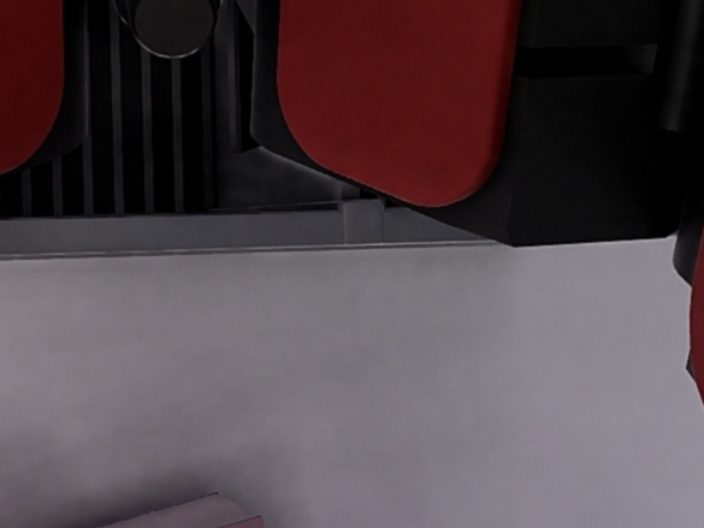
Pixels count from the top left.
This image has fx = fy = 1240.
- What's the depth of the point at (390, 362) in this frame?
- approximately 308 mm
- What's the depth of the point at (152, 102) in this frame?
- approximately 281 mm
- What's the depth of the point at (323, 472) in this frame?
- approximately 304 mm
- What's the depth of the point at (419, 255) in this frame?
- approximately 310 mm
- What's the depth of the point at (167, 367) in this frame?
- approximately 291 mm
